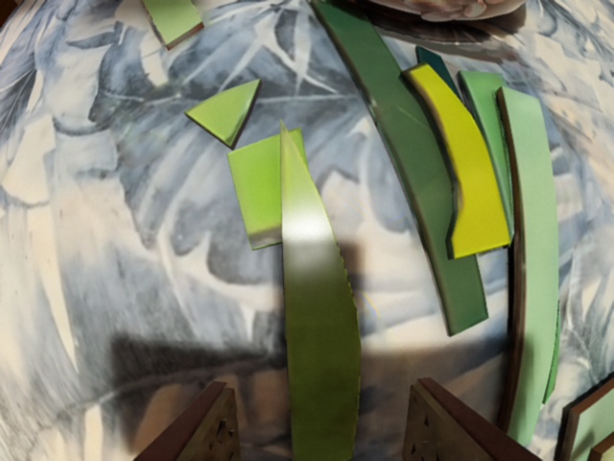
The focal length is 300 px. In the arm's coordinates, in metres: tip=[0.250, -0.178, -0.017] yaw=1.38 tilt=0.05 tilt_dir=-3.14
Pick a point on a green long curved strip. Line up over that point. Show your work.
Green long curved strip: at (318, 291)
Going straight down, the gripper lands at: (320, 393)
Error right in the image ≈ -0.001 m
Error up in the image ≈ 0.032 m
Image right, in the arm's axes = (cos(yaw), sin(yaw)) = (cos(1.38), sin(1.38)) = (0.190, 0.982)
Image up, in the arm's axes = (-sin(yaw), cos(yaw)) = (-0.982, 0.190)
Move = error right × image right + error up × image up = -0.001 × (0.190, 0.982) + 0.032 × (-0.982, 0.190) = (-0.032, 0.005) m
New position = tip + move = (0.250, -0.178) + (-0.032, 0.005) = (0.218, -0.173) m
Length of the move = √((-0.032)² + 0.005²) = 0.032 m
Lined up before the move (within 0.02 m)? 0.032 ≥ 0.02, so no
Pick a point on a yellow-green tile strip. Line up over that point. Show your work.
Yellow-green tile strip: at (474, 225)
Going straight down, the gripper lands at: (320, 393)
Error right in the image ≈ 0.051 m
Error up in the image ≈ 0.053 m
Image right, in the arm's axes = (cos(yaw), sin(yaw)) = (cos(1.38), sin(1.38)) = (0.190, 0.982)
Image up, in the arm's axes = (-sin(yaw), cos(yaw)) = (-0.982, 0.190)
Move = error right × image right + error up × image up = 0.051 × (0.190, 0.982) + 0.053 × (-0.982, 0.190) = (-0.042, 0.060) m
New position = tip + move = (0.250, -0.178) + (-0.042, 0.060) = (0.208, -0.118) m
Length of the move = √((-0.042)² + 0.060²) = 0.073 m
Lined up before the move (within 0.02 m)? 0.073 ≥ 0.02, so no
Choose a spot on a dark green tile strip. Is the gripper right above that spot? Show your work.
Dark green tile strip: at (351, 30)
Going straight down, the gripper lands at: (320, 393)
Error right in the image ≈ 0.014 m
Error up in the image ≈ 0.137 m
Image right, in the arm's axes = (cos(yaw), sin(yaw)) = (cos(1.38), sin(1.38)) = (0.190, 0.982)
Image up, in the arm's axes = (-sin(yaw), cos(yaw)) = (-0.982, 0.190)
Move = error right × image right + error up × image up = 0.014 × (0.190, 0.982) + 0.137 × (-0.982, 0.190) = (-0.132, 0.040) m
New position = tip + move = (0.250, -0.178) + (-0.132, 0.040) = (0.118, -0.138) m
Length of the move = √((-0.132)² + 0.040²) = 0.138 m
Lined up (within 0.02 m)? 0.138 ≥ 0.02, so no
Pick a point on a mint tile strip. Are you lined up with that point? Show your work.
Mint tile strip: at (528, 127)
Going straight down, the gripper lands at: (320, 393)
Error right in the image ≈ 0.084 m
Error up in the image ≈ 0.093 m
Image right, in the arm's axes = (cos(yaw), sin(yaw)) = (cos(1.38), sin(1.38)) = (0.190, 0.982)
Image up, in the arm's axes = (-sin(yaw), cos(yaw)) = (-0.982, 0.190)
Move = error right × image right + error up × image up = 0.084 × (0.190, 0.982) + 0.093 × (-0.982, 0.190) = (-0.075, 0.100) m
New position = tip + move = (0.250, -0.178) + (-0.075, 0.100) = (0.175, -0.078) m
Length of the move = √((-0.075)² + 0.100²) = 0.125 m
Lined up (within 0.02 m)? 0.125 ≥ 0.02, so no
